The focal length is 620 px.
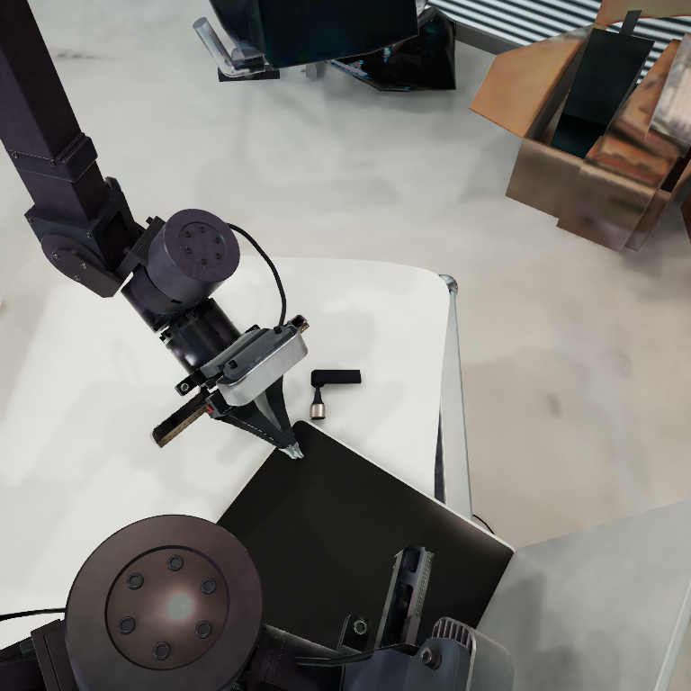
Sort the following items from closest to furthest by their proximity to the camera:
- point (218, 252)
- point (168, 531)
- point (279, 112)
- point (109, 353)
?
point (168, 531) < point (218, 252) < point (109, 353) < point (279, 112)

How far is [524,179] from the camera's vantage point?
1.689 m

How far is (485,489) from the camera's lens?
1.281 metres

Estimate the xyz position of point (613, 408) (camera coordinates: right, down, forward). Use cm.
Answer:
(60.3, 14.1, 139.3)

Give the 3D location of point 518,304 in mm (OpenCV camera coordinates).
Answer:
(434, -103, 1550)

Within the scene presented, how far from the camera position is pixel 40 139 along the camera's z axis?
15.92 inches

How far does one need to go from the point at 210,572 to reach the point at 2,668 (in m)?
0.092

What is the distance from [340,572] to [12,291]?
0.469 meters

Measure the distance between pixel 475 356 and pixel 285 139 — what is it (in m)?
0.919

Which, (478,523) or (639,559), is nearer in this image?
(639,559)

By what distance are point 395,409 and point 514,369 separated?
0.907 m

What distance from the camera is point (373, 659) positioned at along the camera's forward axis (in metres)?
0.229

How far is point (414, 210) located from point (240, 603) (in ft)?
5.273

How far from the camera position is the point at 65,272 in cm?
50.2

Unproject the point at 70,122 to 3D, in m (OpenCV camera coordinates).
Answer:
(-0.187, -0.152, 0.422)

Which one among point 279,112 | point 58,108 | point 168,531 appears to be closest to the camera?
point 168,531

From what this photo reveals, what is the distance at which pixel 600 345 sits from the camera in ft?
4.879

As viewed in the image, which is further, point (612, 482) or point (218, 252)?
point (612, 482)

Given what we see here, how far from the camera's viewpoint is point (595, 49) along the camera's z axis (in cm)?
168.9

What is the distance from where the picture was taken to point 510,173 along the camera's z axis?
1.820 metres

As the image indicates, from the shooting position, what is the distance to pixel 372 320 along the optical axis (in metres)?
0.664

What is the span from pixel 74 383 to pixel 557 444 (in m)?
1.043

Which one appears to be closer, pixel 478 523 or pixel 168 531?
pixel 168 531
